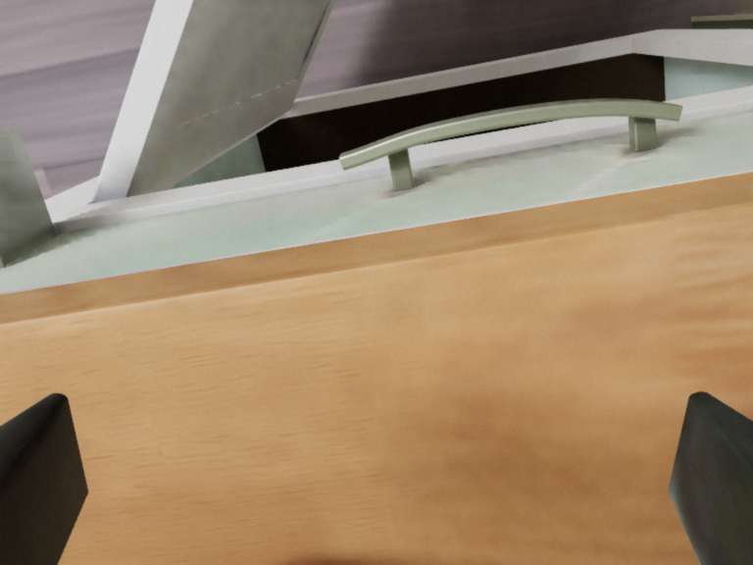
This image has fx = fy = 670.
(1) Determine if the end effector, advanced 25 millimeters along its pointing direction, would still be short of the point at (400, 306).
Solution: Yes.
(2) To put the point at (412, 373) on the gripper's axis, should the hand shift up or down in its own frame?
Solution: Down.
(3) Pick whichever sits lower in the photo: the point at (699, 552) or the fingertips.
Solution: The point at (699, 552).
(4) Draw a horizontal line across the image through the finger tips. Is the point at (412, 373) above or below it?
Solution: Above.
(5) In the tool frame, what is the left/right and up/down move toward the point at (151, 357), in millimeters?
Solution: 51 millimeters left / 20 millimeters down.
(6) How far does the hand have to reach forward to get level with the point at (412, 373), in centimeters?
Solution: 5.7 centimeters.
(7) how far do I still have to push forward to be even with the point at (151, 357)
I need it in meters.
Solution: 0.061 meters.
